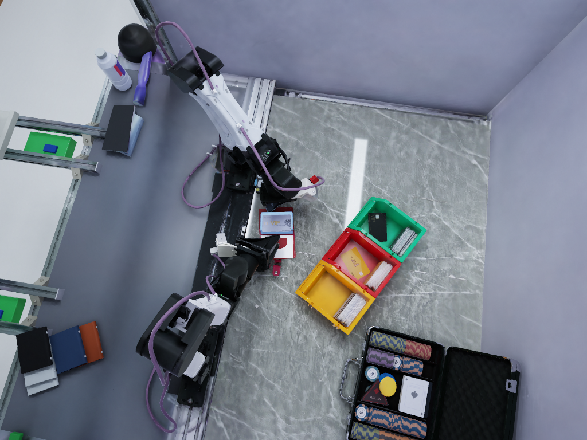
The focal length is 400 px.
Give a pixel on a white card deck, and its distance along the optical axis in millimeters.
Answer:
(414,389), 1039 millimeters

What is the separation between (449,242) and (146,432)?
0.99 metres

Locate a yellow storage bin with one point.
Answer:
[331, 283]

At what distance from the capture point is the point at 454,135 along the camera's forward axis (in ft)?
4.12

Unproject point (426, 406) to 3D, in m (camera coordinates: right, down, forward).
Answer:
(0.349, 0.491, 1.042)

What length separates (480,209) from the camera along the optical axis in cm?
119.1

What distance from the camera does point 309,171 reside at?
1232 millimetres

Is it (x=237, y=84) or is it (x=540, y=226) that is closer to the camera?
(x=540, y=226)

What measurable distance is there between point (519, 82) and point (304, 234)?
741mm

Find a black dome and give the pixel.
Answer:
(130, 43)

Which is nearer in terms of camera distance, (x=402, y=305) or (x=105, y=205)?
(x=402, y=305)

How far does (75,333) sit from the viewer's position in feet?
3.57

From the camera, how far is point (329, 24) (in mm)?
1014

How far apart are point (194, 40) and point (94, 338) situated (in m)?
0.90

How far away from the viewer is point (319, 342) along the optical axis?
1103 millimetres

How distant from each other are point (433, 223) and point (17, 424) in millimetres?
1282

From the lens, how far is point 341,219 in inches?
46.88

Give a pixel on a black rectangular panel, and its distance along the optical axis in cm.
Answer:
(39, 353), 106.4 cm

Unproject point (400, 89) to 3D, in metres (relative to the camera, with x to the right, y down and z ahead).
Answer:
(0.337, -0.411, 1.243)

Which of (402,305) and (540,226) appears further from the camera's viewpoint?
(402,305)

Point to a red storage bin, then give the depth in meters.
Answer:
(372, 249), 1.119 meters

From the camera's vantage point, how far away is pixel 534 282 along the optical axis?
2.900 ft
